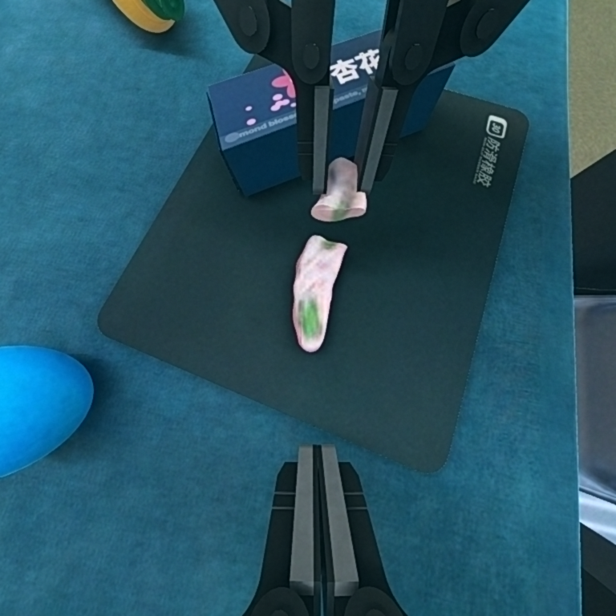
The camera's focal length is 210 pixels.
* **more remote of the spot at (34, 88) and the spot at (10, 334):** The spot at (34, 88).
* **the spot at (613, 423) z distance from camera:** 22.6cm.
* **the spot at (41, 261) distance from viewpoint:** 15.4cm.
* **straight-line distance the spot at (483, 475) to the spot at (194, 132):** 32.8cm.
